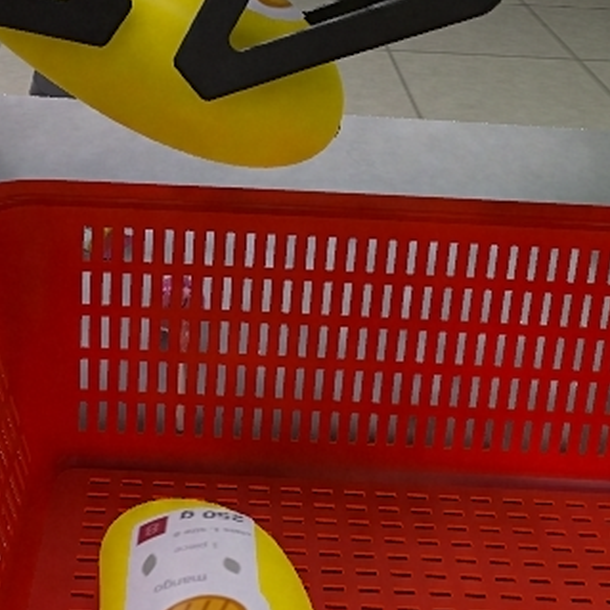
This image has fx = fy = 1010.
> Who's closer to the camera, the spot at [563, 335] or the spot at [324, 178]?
The spot at [563, 335]
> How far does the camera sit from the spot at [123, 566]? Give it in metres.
0.294 metres
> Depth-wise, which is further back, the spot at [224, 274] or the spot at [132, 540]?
The spot at [224, 274]
